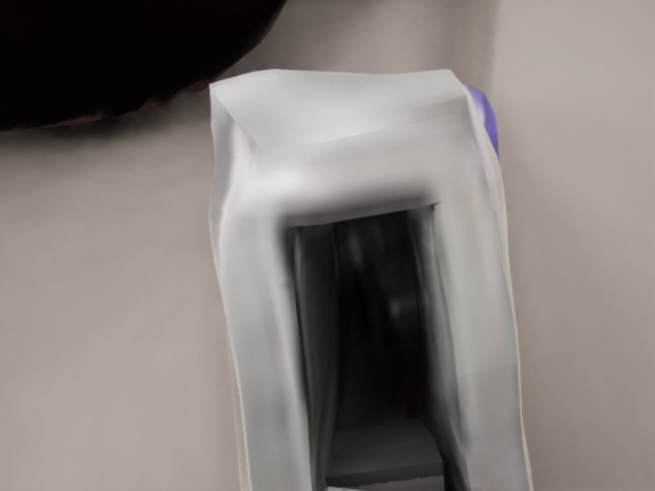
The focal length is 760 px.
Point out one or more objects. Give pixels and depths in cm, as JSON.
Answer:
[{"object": "grey tape dispenser", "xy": [398, 305], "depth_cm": 20.8}]

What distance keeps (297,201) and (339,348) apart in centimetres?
6.0

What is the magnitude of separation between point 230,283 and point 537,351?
0.14 metres

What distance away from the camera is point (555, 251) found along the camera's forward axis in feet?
0.82

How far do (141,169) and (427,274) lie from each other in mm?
126

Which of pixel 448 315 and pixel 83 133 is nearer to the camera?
pixel 448 315

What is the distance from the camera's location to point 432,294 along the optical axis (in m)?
0.17

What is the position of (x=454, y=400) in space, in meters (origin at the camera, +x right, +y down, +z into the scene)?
(0.025, 0.031, 0.151)

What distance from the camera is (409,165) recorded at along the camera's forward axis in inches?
5.66

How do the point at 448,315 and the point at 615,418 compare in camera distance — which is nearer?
the point at 448,315

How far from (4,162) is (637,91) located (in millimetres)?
212

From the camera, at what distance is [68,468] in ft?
0.84

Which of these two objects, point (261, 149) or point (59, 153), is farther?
point (59, 153)

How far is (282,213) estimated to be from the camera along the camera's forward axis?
0.472 ft

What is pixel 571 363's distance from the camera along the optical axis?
0.25 m

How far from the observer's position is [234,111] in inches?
6.30

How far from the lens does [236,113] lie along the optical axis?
159 millimetres

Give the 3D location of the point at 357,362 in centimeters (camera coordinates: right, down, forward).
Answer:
(0.8, 3.2, 20.7)
